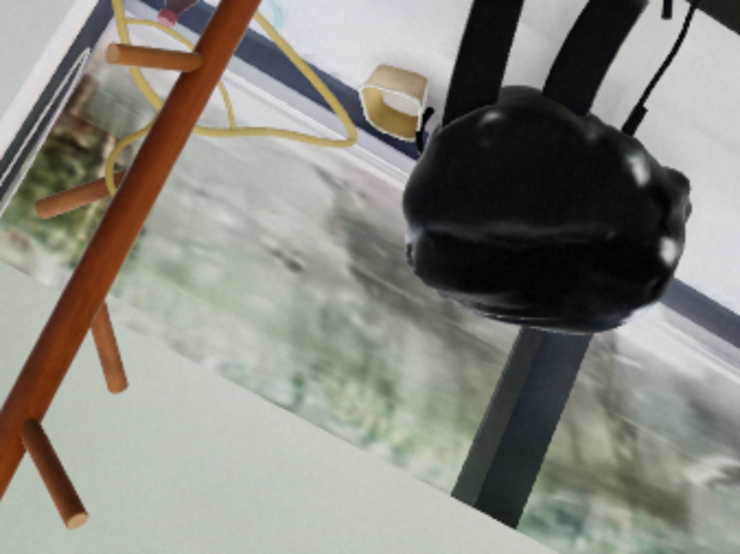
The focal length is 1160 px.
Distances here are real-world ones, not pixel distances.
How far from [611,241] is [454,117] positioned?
0.894 ft

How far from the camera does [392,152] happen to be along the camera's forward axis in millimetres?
1920

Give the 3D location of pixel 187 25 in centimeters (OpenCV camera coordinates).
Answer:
(-29.1, -40.1, 182.1)

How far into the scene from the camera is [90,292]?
2.983ft

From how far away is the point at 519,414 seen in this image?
1.870 meters

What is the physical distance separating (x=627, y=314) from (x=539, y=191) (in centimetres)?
20.9

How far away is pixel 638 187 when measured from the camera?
5.203 feet

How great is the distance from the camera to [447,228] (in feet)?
5.069

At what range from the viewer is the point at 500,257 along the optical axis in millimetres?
1540

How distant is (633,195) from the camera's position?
5.193 feet

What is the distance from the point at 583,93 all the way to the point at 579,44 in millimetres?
68

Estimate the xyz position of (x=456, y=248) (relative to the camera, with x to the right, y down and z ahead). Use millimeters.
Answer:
(116, -39, 1557)

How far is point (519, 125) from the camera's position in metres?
1.544
